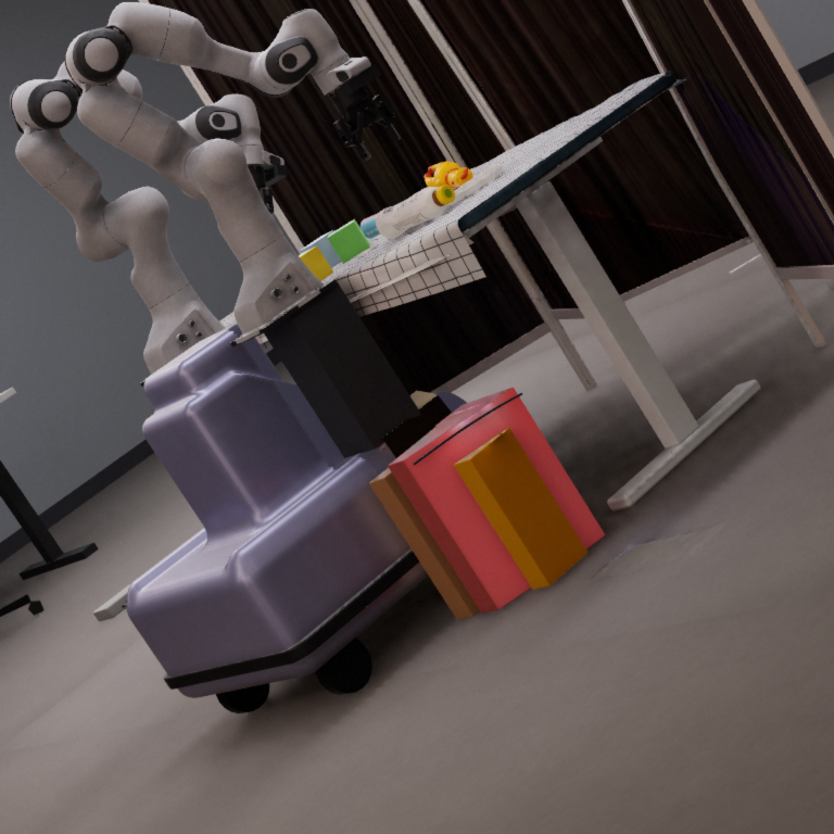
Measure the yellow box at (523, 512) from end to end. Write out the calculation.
Physical span ≈ 31.4 cm
Edge pixels: (481, 446), (563, 574)
Span in pixels = sqrt((563 - 481)^2 + (574 - 446)^2) = 152 px
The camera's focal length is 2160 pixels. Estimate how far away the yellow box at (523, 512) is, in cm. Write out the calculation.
Depth = focal length * physical span / span in pixels = 2160 * 31.4 / 152 = 446.2 cm
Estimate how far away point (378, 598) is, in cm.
450.5
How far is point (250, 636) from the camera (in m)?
4.431
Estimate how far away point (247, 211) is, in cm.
448.1
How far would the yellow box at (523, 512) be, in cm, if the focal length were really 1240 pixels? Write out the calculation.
Depth = focal length * physical span / span in pixels = 1240 * 31.4 / 152 = 256.2 cm
